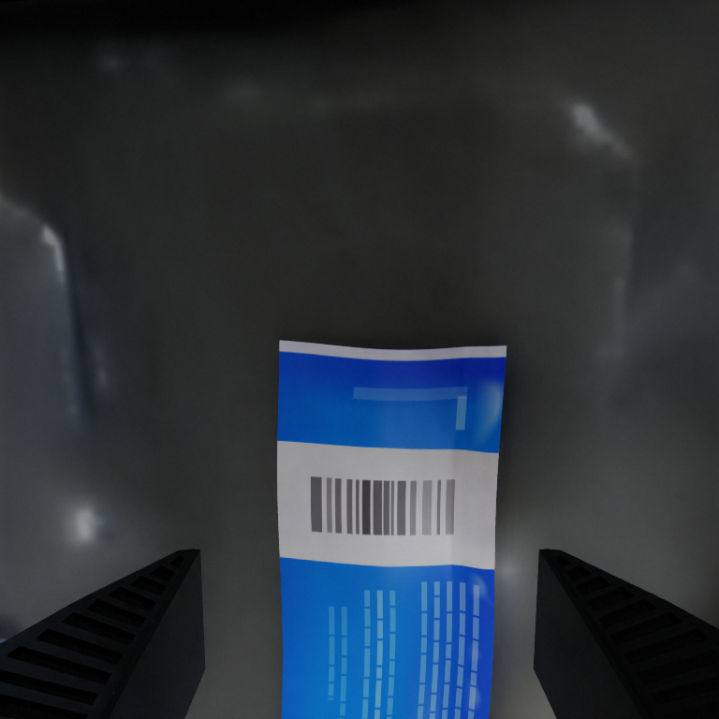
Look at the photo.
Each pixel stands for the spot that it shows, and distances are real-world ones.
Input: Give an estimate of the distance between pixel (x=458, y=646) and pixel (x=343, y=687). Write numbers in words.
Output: thirty-three millimetres
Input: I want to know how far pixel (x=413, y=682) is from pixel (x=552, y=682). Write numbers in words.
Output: sixty millimetres
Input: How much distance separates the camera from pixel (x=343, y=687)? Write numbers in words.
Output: one hundred seventy-two millimetres
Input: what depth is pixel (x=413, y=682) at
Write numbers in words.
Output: one hundred seventy-one millimetres
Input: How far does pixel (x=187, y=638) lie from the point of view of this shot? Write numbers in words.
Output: one hundred twenty-one millimetres
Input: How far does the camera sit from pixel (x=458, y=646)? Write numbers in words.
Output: one hundred seventy millimetres
